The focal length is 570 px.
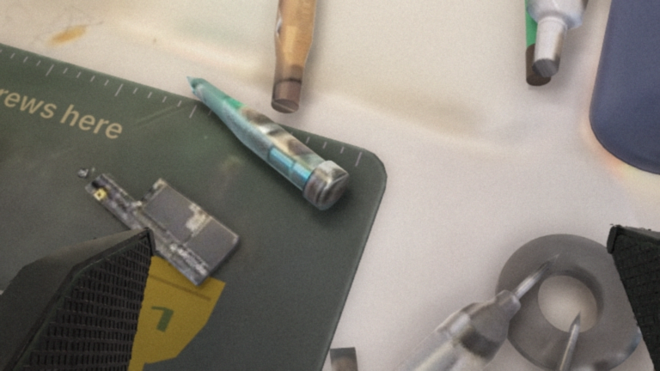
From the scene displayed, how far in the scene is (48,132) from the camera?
25.5cm

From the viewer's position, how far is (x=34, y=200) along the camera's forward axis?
0.793 feet

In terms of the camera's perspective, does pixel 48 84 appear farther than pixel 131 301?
Yes

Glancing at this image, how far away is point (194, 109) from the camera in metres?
0.25

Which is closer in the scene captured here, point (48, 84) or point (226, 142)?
point (226, 142)

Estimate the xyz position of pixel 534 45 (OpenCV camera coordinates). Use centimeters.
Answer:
(8.6, -5.9, 23.9)

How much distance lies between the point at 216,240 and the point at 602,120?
16.2cm

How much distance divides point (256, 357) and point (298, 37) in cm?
13.3

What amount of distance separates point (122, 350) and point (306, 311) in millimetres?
126

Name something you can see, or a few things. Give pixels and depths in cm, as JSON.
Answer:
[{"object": "phone logic board", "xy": [212, 240], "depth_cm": 22.3}, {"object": "multicolored screwdriver", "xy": [306, 173], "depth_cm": 21.6}, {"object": "silver screwdriver", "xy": [569, 351], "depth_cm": 18.8}]

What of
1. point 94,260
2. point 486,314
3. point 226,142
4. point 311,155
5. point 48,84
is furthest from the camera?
point 48,84

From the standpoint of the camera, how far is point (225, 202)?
233 millimetres

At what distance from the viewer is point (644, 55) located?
0.24 m

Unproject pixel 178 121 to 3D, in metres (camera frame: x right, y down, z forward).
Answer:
(-0.067, -0.028, 0.250)

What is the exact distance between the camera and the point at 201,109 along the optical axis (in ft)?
0.82

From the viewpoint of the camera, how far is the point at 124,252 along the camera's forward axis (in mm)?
91

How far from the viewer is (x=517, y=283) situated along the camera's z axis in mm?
202

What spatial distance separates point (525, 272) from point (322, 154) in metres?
0.09
